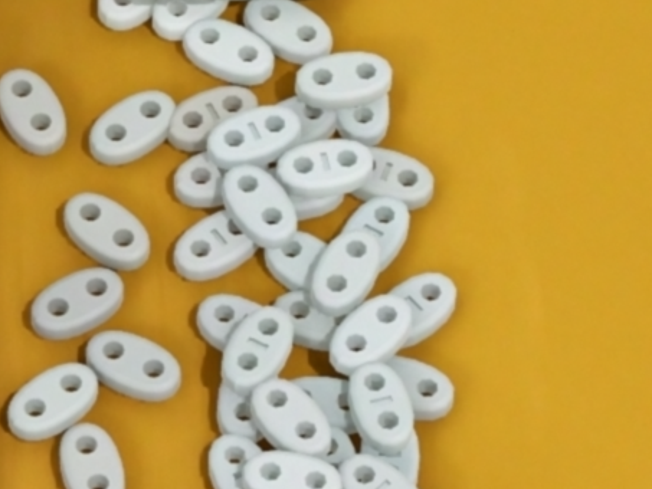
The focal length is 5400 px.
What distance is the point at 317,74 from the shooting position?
1.25m

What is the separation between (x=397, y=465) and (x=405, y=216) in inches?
2.57

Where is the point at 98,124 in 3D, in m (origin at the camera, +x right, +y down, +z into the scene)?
(-0.052, -0.028, 1.243)

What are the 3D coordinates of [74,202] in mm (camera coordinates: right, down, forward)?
(-58, -10, 1232)

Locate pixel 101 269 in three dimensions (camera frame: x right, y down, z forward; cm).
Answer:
(-5.1, 0.6, 122.3)

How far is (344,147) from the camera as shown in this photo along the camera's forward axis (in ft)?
4.05

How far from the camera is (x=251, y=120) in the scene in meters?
1.24

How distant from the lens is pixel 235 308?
3.997 ft

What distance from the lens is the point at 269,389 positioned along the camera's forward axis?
1201 millimetres

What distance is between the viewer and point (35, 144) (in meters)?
1.24

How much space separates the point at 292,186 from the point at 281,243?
15mm

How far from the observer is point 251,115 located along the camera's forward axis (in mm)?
1239

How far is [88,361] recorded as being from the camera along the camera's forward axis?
3.977 ft

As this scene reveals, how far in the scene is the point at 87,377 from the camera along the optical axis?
3.962 ft
